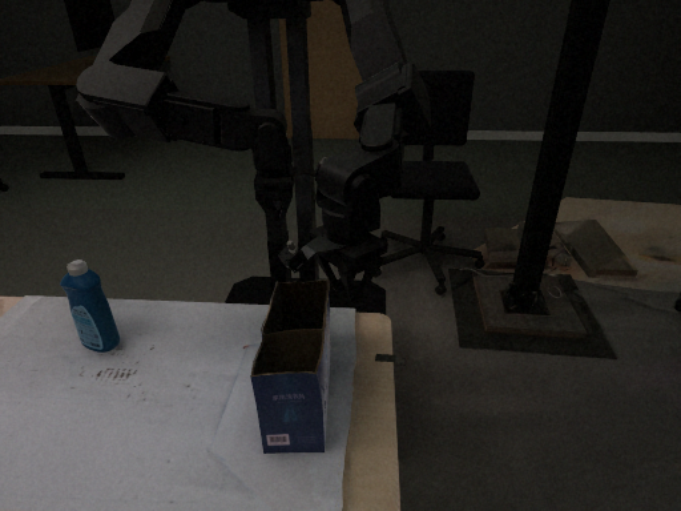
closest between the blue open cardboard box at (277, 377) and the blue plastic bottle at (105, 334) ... blue open cardboard box
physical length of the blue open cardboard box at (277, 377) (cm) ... 29
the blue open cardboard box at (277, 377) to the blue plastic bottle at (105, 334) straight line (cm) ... 45
